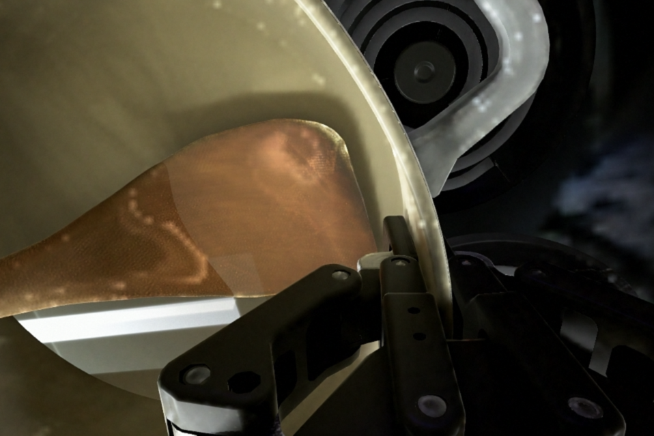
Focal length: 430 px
the wooden spatula at (89, 265) horizontal side vs hand: left
approach-axis distance from the fingertips to the wooden spatula at (89, 265): 0.005 metres
